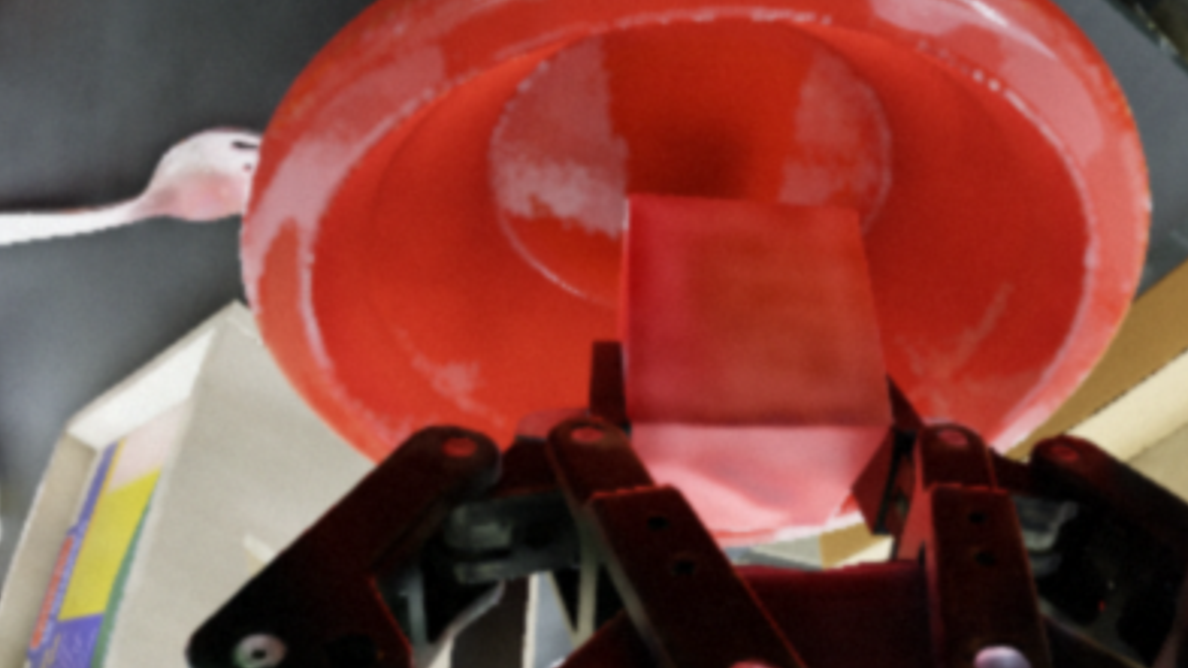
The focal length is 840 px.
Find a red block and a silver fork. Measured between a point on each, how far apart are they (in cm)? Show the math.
Red block: pixel (799, 412), depth ≈ 13.4 cm
Silver fork: pixel (213, 191), depth ≈ 19.0 cm
Gap across the image ≈ 13.7 cm
Depth gap = 19.0 - 13.4 = 5.6 cm
Straight-line distance = √(gap across the image² + depth gap²) = √(13.7² + 5.6²) = 14.8 cm
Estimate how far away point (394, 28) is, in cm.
10.5
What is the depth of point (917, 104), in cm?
15.9
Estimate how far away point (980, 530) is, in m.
0.092
